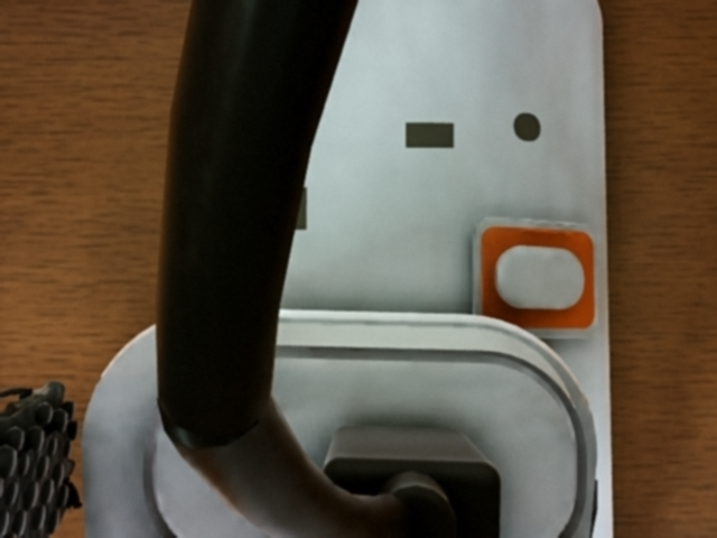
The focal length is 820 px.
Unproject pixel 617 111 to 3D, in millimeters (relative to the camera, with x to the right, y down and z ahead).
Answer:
(48, -29, 151)

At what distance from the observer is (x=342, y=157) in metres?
0.121

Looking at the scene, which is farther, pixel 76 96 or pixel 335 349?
pixel 76 96

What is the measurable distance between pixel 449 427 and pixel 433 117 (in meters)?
0.052

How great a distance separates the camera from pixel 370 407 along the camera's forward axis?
87 mm

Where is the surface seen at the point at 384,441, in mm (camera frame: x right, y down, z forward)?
(2, 16, 74)

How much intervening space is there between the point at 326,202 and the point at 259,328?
0.095 m

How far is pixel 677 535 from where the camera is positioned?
145mm

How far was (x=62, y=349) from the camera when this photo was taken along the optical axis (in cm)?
14.8

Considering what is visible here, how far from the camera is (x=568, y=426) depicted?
88 mm

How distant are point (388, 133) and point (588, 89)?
35 mm

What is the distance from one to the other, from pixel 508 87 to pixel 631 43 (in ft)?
0.140

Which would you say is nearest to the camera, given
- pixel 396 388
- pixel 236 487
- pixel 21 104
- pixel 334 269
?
pixel 236 487

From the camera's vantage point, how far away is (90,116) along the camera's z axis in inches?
5.95

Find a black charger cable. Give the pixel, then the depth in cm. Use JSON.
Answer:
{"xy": [215, 339], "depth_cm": 2.6}

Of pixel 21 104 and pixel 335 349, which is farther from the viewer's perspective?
pixel 21 104

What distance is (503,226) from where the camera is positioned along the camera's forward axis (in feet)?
0.391

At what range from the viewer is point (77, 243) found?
0.490ft
